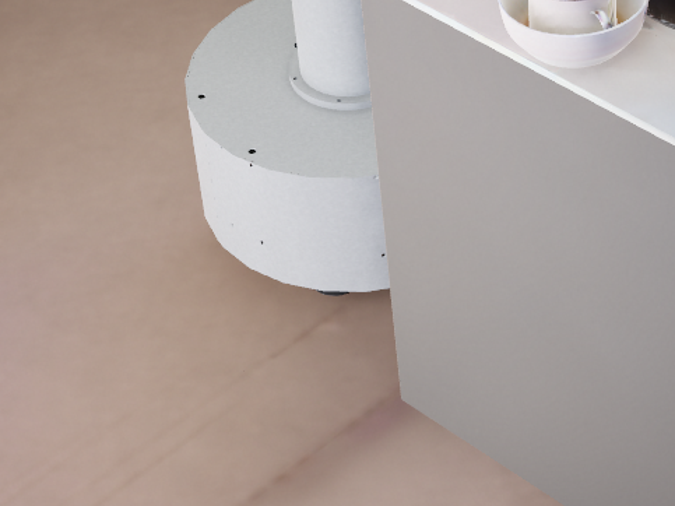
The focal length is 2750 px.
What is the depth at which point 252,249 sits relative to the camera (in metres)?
4.12

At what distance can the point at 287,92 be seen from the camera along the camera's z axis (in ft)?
13.47

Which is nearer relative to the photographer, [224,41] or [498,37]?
[498,37]

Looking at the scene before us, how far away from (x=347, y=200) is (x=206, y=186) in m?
0.29

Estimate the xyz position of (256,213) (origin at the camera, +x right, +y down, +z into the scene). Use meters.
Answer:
(-0.119, -0.059, 4.054)

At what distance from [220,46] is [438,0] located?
88.1 cm

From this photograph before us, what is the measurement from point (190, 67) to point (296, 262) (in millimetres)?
351

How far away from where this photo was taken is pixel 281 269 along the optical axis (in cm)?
409.8

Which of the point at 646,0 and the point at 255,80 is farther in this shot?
the point at 255,80

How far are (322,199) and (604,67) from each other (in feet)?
2.66

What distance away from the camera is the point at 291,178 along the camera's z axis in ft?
13.01

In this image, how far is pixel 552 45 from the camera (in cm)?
318.6

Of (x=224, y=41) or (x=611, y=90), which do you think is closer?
(x=611, y=90)

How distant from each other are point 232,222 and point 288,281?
0.12 meters

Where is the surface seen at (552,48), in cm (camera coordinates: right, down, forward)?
(25.0, -23.8, 319.0)

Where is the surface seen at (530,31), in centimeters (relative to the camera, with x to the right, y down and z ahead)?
(22.4, -25.7, 318.8)

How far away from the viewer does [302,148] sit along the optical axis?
13.132 ft

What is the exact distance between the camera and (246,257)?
413.9 cm

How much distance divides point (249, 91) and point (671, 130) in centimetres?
110.0

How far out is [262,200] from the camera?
402.7 cm

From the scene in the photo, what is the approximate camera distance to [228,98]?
13.481ft
